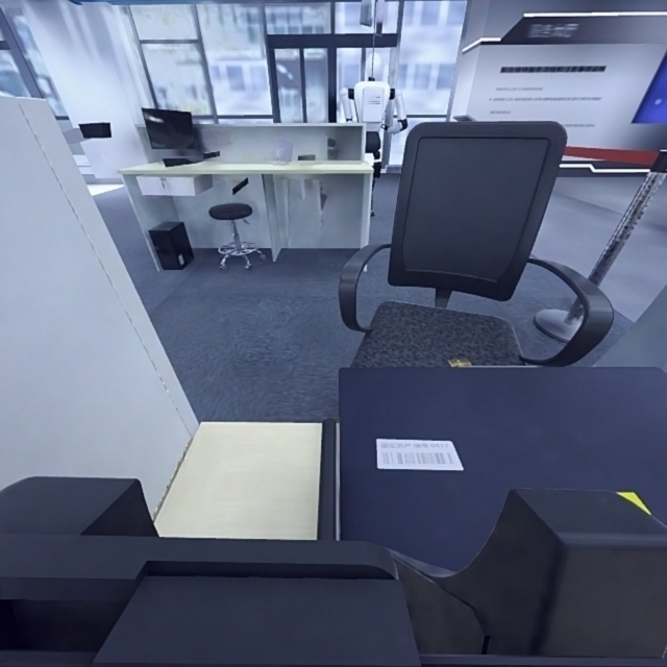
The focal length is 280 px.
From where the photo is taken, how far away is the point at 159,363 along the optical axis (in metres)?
0.224

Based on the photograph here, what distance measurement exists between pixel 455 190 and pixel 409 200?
0.465 ft

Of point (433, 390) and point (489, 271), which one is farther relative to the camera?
point (489, 271)

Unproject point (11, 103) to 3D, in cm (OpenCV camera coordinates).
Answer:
(-13.9, -9.9, 12.3)

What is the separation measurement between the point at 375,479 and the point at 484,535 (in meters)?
0.075

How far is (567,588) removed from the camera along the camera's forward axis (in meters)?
0.040

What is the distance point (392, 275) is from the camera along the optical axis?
3.403ft

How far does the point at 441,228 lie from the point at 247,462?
36.21 inches

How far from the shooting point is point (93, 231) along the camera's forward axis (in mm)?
163

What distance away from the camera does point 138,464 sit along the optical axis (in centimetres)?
20.1

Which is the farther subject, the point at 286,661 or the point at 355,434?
the point at 355,434

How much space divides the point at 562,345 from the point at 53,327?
197.6 centimetres

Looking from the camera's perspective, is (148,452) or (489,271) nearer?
(148,452)

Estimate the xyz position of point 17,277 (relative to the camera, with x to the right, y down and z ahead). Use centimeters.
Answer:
(-13.9, -2.5, 12.5)

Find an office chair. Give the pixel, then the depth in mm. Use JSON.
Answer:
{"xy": [467, 224], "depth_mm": 902}

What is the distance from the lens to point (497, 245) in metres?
0.890

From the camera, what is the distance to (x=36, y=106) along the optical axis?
133 mm

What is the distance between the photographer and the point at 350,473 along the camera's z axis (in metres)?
0.218
